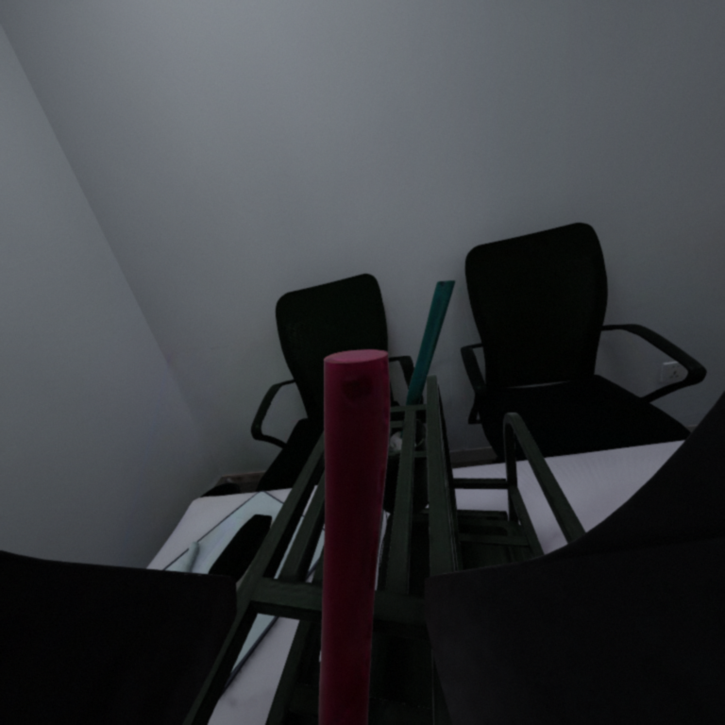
Q: Does the utensil at <351, 526> or point <286, 138> sit farther from the camera?
A: point <286, 138>
Q: Nearer to camera: point <28, 590>, or point <174, 513>?
A: point <28, 590>
Q: Need depth of point <69, 71> from the camera. (Unit: millimeters) Number only.
A: 1039
Q: Distance, the utensil at <351, 526> to point <286, 138> in millimeters? Number only.
A: 1337
Q: Give the depth of point <353, 206> relative to the camera. (Unit: millimeters) Number only.
A: 1096
